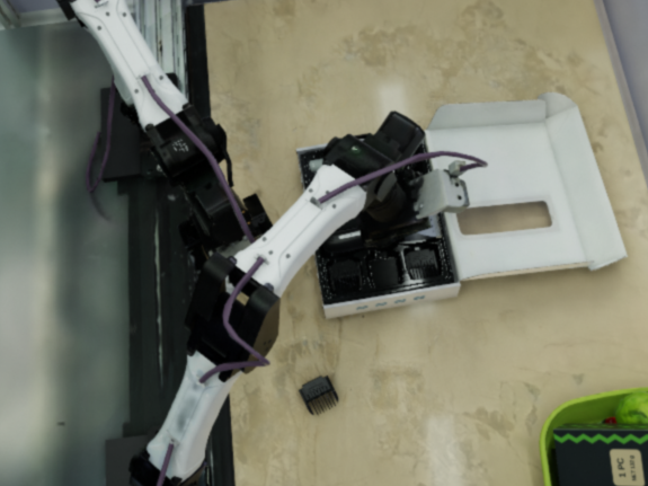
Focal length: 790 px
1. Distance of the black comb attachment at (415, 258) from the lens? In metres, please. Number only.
1.22
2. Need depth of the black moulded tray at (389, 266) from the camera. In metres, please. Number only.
1.22
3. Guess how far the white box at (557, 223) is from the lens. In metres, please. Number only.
1.24
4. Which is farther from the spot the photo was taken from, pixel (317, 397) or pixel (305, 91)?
pixel (305, 91)
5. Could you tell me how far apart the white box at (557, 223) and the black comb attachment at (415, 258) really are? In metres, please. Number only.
0.23
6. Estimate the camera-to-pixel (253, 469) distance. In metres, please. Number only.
1.17
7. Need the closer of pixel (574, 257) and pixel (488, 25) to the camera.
pixel (574, 257)
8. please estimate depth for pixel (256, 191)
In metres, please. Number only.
1.33
